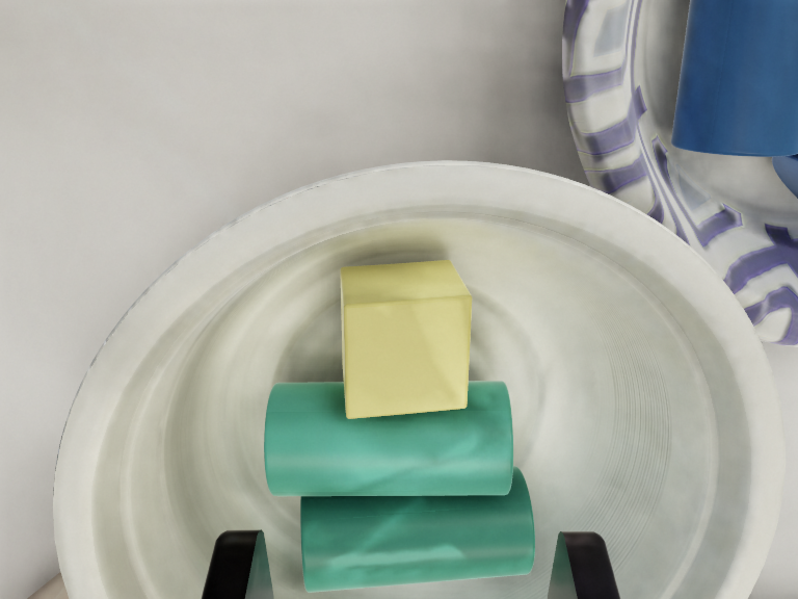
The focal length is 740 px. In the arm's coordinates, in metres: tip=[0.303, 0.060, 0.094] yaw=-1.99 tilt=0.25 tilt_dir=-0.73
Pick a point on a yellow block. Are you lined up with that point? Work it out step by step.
Yellow block: at (382, 326)
Going straight down, the gripper lands at: (387, 407)
Error right in the image ≈ -0.002 m
Error up in the image ≈ 0.021 m
Image right, in the arm's axes = (cos(yaw), sin(yaw)) = (cos(-1.99), sin(-1.99)) = (-0.407, -0.913)
Image up, in the arm's axes = (-sin(yaw), cos(yaw)) = (0.913, -0.407)
Move = error right × image right + error up × image up = -0.002 × (-0.407, -0.913) + 0.021 × (0.913, -0.407) = (0.020, -0.007) m
Goal = tip + move = (0.303, 0.060) + (0.020, -0.007) = (0.323, 0.053) m
Distance to move = √(0.020² + (-0.007)²) = 0.021 m
Lined up (within 0.02 m)? 0.021 ≥ 0.02, so no
